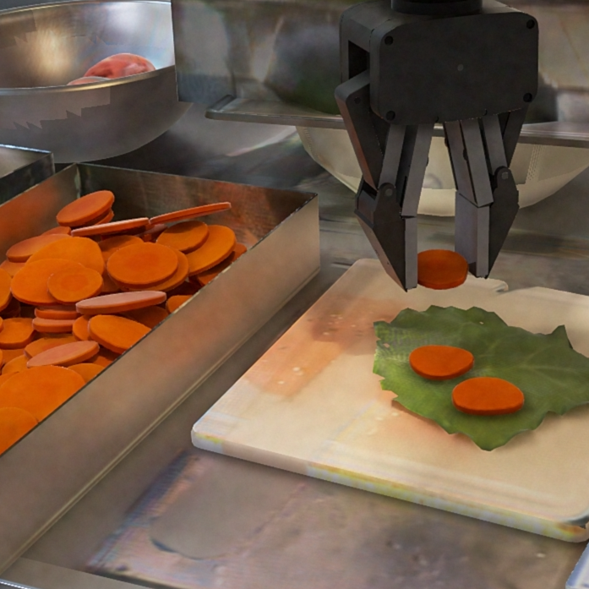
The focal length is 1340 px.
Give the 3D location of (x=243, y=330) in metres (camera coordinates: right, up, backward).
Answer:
(-0.027, -0.019, -0.699)

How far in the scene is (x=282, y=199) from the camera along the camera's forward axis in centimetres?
77.5

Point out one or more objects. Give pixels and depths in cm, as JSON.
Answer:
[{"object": "orange carrot slice", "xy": [144, 259], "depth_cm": 71.6}]

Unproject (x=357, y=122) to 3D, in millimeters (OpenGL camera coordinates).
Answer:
(29, 79, -617)

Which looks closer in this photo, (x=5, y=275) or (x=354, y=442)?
(x=354, y=442)

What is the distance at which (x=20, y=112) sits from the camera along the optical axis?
0.901 meters

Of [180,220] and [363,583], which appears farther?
[180,220]

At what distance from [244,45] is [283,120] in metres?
0.068

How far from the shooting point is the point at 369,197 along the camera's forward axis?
641 millimetres

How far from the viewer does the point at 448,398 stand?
2.038ft

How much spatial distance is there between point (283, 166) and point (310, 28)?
154 mm

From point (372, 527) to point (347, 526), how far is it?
0.010 meters

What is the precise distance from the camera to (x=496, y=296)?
0.726m

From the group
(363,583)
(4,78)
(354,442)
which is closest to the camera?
(363,583)

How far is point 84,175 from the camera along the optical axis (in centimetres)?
82.9

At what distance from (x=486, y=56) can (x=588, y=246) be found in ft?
0.773

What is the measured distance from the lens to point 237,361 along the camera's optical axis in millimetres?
685

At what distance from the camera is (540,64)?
0.775m
